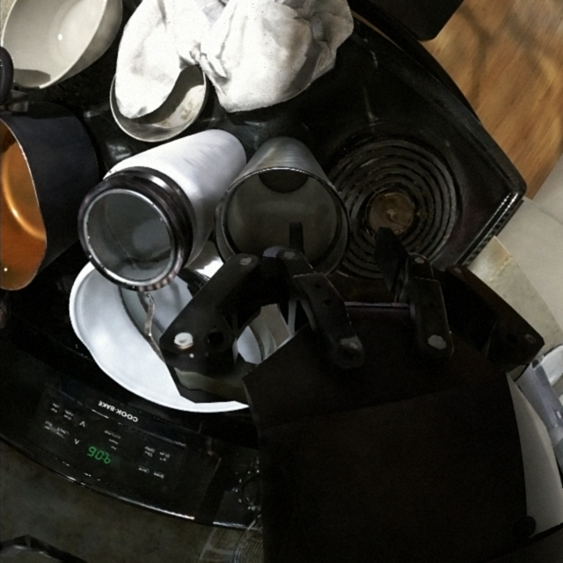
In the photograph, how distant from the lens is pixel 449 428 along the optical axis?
0.04 metres

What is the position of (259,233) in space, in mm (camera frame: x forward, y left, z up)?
(224, 18, 38)

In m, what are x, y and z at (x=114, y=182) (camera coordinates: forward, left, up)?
(0.113, 0.079, 0.047)

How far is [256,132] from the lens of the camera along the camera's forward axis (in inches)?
11.52

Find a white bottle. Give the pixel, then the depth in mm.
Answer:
(147, 247), 186 mm

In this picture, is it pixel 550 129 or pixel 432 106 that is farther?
pixel 550 129

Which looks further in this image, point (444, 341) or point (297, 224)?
point (297, 224)

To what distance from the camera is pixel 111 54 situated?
0.706ft

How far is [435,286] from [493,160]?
337 millimetres

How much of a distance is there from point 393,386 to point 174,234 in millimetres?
113

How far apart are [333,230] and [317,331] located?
4.47 inches

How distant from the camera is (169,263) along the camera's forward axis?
137 mm

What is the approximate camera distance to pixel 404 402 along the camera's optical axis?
4.4 centimetres

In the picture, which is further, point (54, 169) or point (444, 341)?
point (54, 169)

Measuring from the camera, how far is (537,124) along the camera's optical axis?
90.8 cm

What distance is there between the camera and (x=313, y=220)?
0.759 feet

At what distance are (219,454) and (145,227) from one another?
13.83 inches

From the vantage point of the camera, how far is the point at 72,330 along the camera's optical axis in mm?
394
